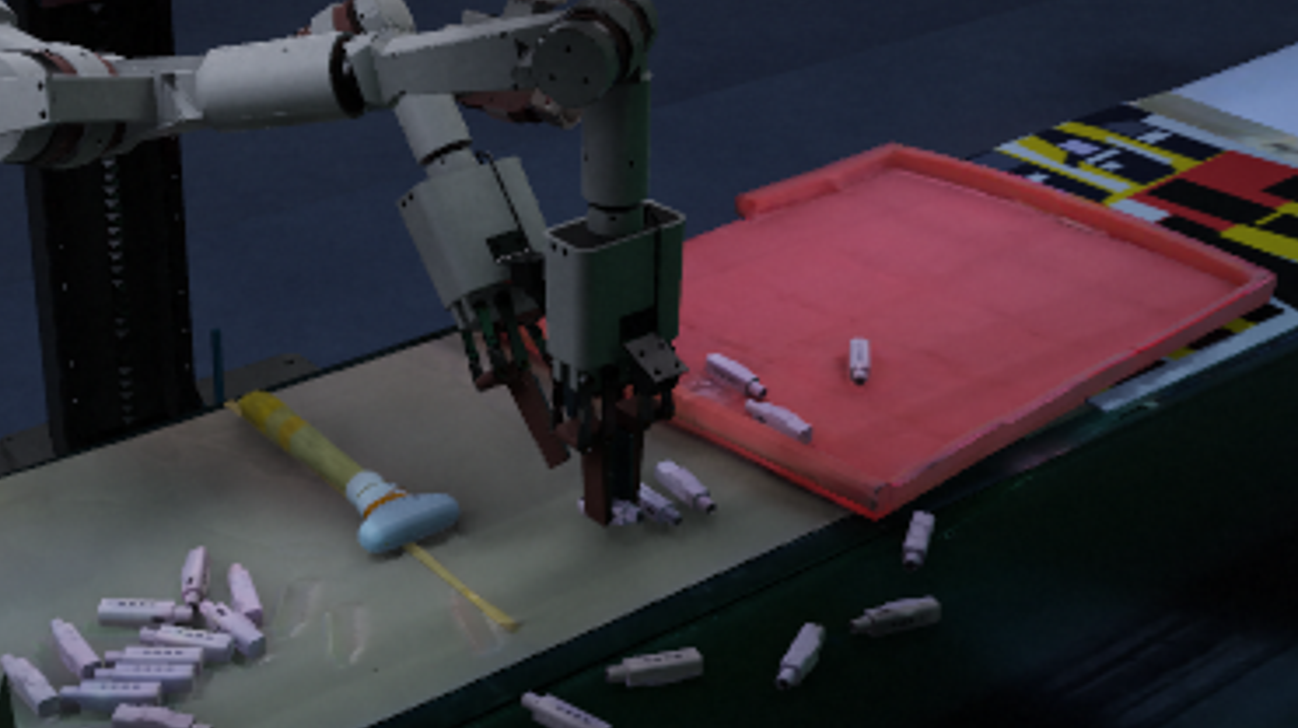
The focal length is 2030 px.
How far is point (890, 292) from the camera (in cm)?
161.6
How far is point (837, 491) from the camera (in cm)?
134.0
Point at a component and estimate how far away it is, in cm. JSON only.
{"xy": [897, 614], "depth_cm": 122.5}
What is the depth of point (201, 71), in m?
1.25
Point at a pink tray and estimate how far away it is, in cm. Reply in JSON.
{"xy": [981, 341], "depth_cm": 153.8}
